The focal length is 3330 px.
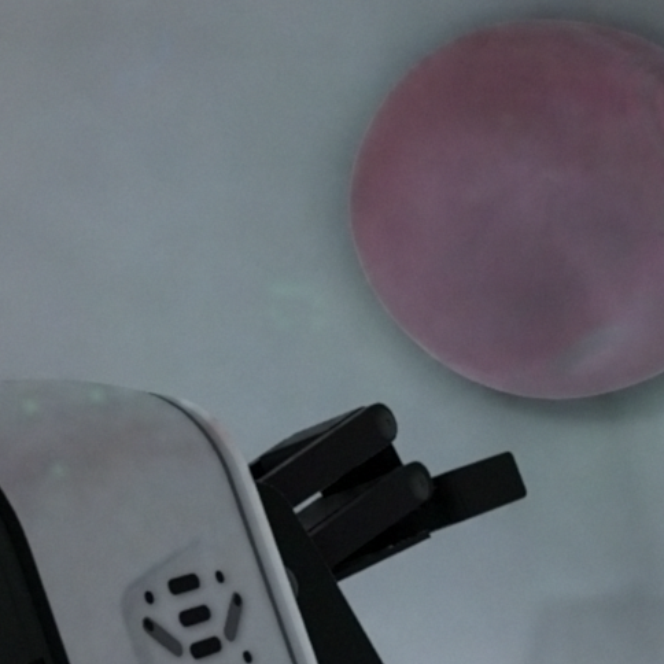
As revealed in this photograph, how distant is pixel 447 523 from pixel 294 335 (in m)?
0.116

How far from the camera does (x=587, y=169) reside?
555 mm

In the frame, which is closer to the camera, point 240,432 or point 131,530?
point 131,530

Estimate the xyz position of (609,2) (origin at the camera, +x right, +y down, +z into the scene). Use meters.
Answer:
(0.051, -0.061, 0.612)

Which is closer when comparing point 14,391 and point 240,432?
point 14,391

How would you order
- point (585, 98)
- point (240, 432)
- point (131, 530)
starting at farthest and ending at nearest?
point (240, 432)
point (585, 98)
point (131, 530)

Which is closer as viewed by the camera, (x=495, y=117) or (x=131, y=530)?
(x=131, y=530)

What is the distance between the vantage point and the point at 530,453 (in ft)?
1.955

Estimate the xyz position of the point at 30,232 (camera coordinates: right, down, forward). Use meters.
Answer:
(-0.055, -0.018, 0.610)

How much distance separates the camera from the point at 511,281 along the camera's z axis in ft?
1.845

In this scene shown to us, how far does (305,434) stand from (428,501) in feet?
0.071

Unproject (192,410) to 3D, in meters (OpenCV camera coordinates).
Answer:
(-0.013, 0.007, 0.311)

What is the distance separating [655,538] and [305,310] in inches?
2.96

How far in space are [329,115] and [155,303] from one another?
47 millimetres

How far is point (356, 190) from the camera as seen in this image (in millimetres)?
584

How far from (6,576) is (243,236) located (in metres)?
0.333

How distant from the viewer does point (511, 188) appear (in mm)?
557

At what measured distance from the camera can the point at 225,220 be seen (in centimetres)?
60.8

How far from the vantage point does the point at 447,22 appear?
613 millimetres

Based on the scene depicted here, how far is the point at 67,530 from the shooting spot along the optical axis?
11.12 inches

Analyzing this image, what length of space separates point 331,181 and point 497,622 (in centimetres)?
8.6

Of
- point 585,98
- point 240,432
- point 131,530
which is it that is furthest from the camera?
point 240,432

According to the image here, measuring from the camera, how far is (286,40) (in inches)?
24.18
